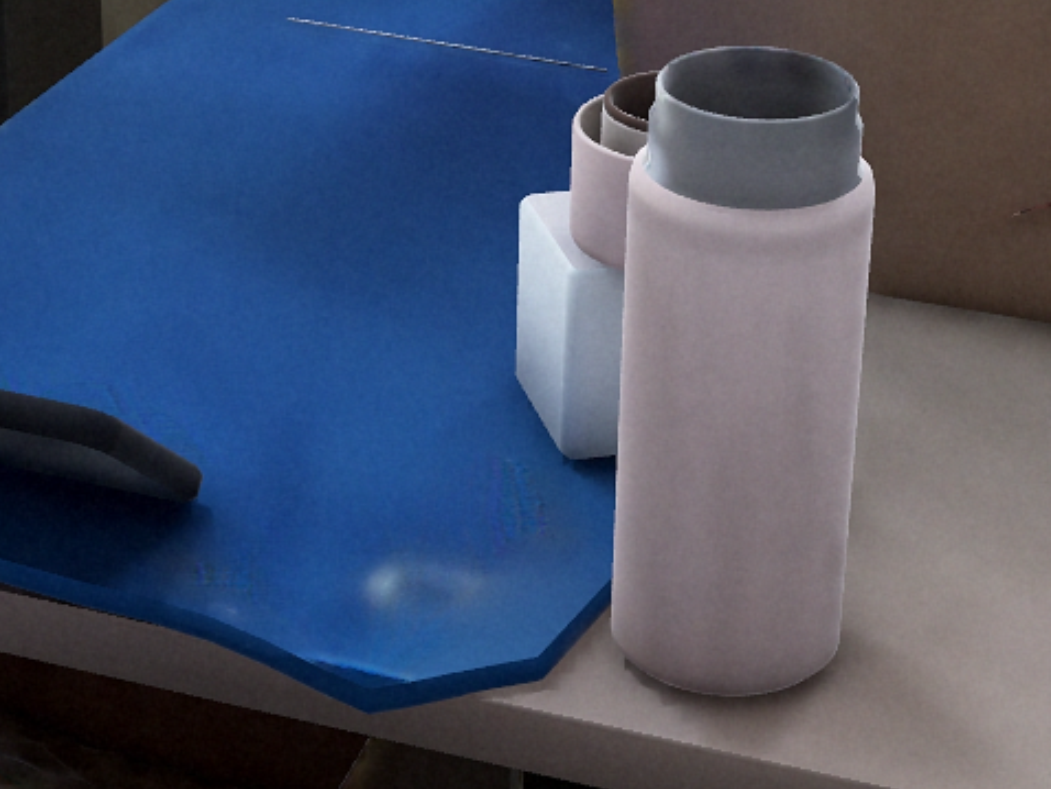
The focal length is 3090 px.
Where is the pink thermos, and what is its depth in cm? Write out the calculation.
Pixel: (742, 183)
Edge pixels: (718, 694), (761, 46)
Size in the image = sqrt((761 - 718)^2 + (694 - 46)^2) = 649 px
Actual size ≈ 16.9 cm
Distance = focal length * actual size / size in the image = 3090 * 16.9 / 649 = 80.5 cm
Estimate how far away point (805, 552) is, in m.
0.80
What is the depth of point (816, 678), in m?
0.82
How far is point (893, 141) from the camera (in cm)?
101.1
